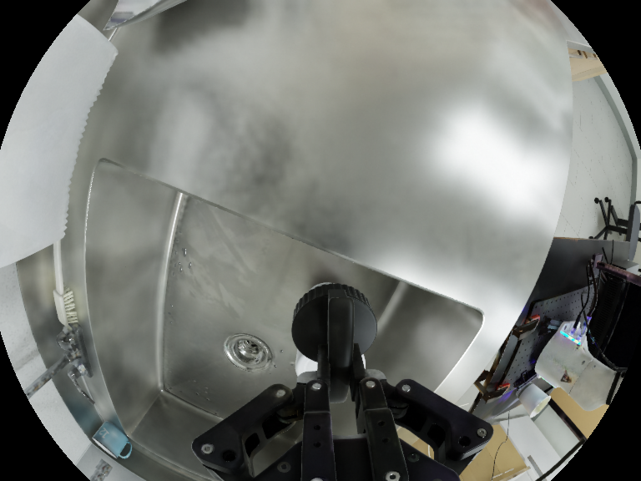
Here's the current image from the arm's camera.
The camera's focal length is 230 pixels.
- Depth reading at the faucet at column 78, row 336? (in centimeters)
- 23.0cm.
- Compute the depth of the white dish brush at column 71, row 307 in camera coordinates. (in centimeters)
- 22.4cm.
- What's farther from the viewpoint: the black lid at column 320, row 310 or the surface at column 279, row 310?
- The surface at column 279, row 310.
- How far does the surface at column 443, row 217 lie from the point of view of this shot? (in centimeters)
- 20.5cm.
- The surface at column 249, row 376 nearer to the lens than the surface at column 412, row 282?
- No.
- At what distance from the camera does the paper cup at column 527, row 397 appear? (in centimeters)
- 36.3cm.
